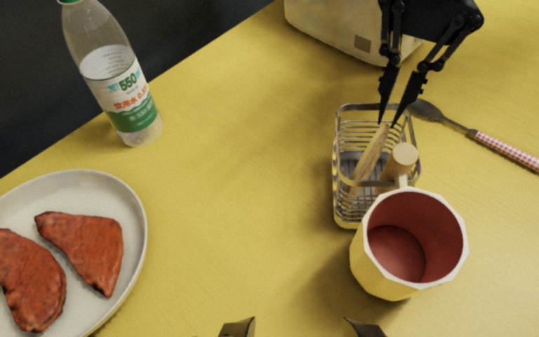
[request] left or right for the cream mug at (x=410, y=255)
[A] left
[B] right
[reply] B
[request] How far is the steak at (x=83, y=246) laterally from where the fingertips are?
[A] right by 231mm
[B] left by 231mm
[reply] B
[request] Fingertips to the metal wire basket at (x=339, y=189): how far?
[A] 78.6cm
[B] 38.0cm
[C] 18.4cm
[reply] C
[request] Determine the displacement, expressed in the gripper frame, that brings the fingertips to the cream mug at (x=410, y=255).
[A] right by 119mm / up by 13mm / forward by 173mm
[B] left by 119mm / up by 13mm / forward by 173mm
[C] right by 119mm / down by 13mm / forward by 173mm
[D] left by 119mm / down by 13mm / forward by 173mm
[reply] A
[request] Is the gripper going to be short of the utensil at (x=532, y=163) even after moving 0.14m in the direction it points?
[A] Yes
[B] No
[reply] A
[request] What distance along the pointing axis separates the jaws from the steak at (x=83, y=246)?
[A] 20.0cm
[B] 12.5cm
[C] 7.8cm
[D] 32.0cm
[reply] A
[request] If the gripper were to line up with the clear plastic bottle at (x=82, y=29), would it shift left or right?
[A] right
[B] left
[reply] B
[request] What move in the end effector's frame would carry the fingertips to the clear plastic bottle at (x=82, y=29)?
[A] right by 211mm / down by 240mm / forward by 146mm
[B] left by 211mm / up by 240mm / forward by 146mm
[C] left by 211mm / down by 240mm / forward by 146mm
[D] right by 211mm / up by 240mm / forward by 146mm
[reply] B
